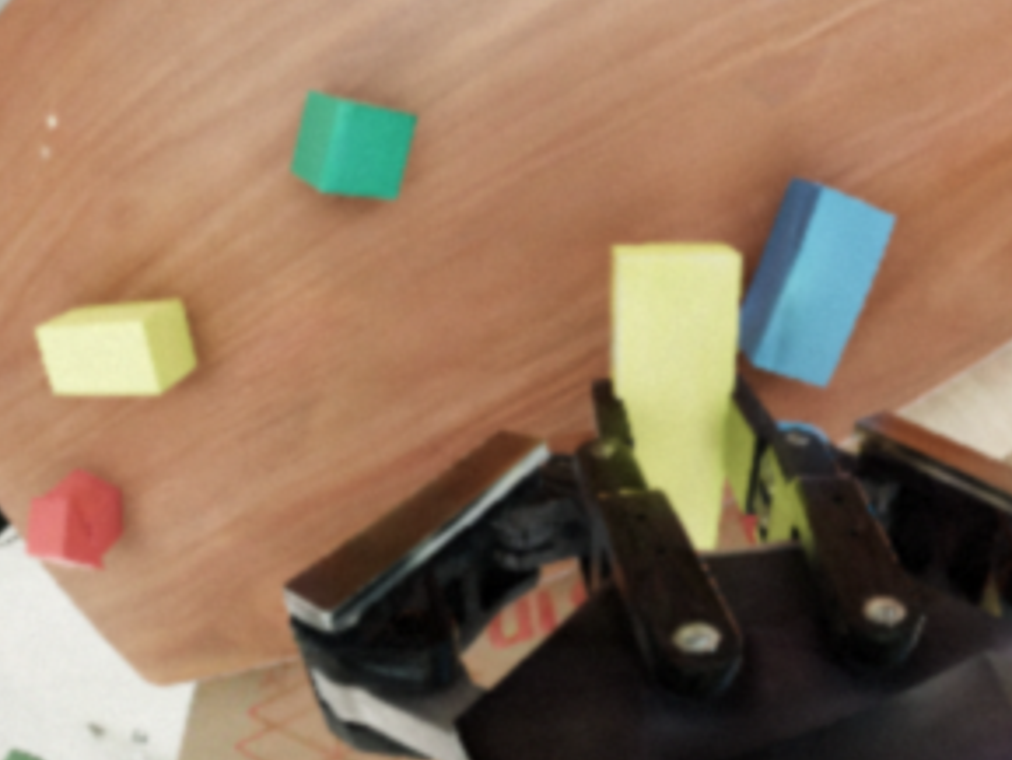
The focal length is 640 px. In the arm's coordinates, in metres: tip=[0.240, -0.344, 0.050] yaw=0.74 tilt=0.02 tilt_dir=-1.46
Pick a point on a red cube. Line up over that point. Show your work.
Red cube: at (103, 502)
Spot straight below the gripper: (640, 341)
Gap right in the image ≈ -0.239 m
Gap up in the image ≈ -0.073 m
Image right, in the arm's axes = (cos(yaw), sin(yaw)) = (cos(0.74), sin(0.74)) = (0.738, 0.674)
Image up, in the arm's axes = (-sin(yaw), cos(yaw)) = (-0.674, 0.738)
Move = gap right × image right + gap up × image up = -0.239 × (0.738, 0.674) + (-0.073) × (-0.674, 0.738) = (-0.127, -0.215) m
New position = tip + move = (0.240, -0.344) + (-0.127, -0.215) = (0.113, -0.559) m
Distance to move = √((-0.127)² + (-0.215)²) = 0.250 m
Already lined up (within 0.02 m)? 0.250 ≥ 0.02, so no
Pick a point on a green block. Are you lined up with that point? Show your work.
Green block: at (351, 162)
Spot straight below the gripper: (640, 341)
Gap right in the image ≈ -0.092 m
Gap up in the image ≈ 0.067 m
Image right, in the arm's axes = (cos(yaw), sin(yaw)) = (cos(0.74), sin(0.74)) = (0.738, 0.674)
Image up, in the arm's axes = (-sin(yaw), cos(yaw)) = (-0.674, 0.738)
Move = gap right × image right + gap up × image up = -0.092 × (0.738, 0.674) + 0.067 × (-0.674, 0.738) = (-0.113, -0.013) m
New position = tip + move = (0.240, -0.344) + (-0.113, -0.013) = (0.127, -0.357) m
Distance to move = √((-0.113)² + (-0.013)²) = 0.114 m
Lined up (within 0.02 m)? 0.114 ≥ 0.02, so no
